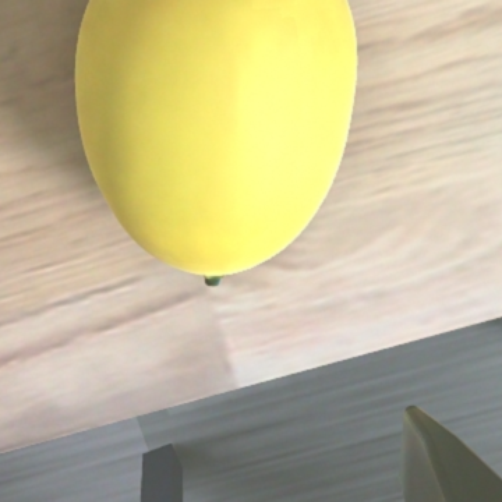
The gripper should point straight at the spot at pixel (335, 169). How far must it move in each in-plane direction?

Right 1.6 inches, up 1.0 inches.

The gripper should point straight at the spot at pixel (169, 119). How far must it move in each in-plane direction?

Right 0.0 inches, up 1.7 inches.

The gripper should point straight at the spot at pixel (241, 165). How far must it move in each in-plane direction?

Right 0.6 inches, up 1.3 inches.

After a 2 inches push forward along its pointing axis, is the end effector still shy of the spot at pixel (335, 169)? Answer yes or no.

Yes.

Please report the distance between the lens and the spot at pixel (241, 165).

8.6 inches.

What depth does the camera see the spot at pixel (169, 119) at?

8.5 inches.

